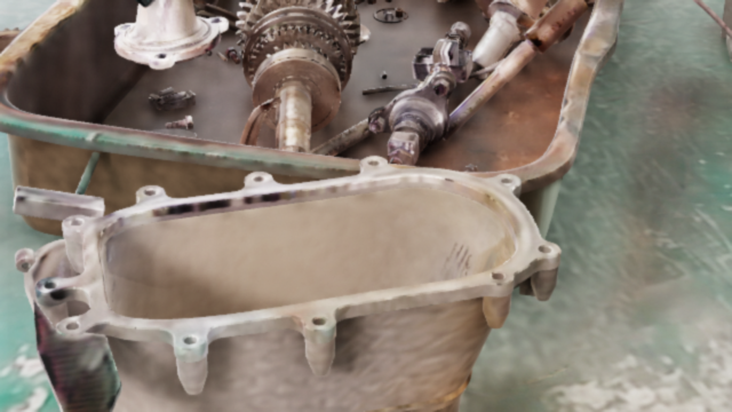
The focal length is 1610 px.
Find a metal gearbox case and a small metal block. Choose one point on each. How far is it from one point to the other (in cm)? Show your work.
Metal gearbox case: pixel (411, 294), depth ≈ 85.0 cm
Small metal block: pixel (168, 97), depth ≈ 134.7 cm
Gap in the image plane ≈ 23.3 cm
Depth gap = 134.7 - 85.0 = 49.7 cm
Distance = √(gap in the image plane² + depth gap²) = √(23.3² + 49.7²) = 54.9 cm
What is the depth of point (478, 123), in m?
1.332
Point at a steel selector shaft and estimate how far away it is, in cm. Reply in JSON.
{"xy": [440, 73], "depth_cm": 125.8}
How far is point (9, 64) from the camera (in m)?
1.198
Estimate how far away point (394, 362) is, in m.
0.875
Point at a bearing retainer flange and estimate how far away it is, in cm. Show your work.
Position in the image: (182, 41)
Opposite edges: (115, 34), (220, 34)
Span in pixels = 220 - 115 = 105 px
True span ≈ 8.1 cm
Depth = focal length · true span / span in pixels = 1610 · 8.1 / 105 = 124.2 cm
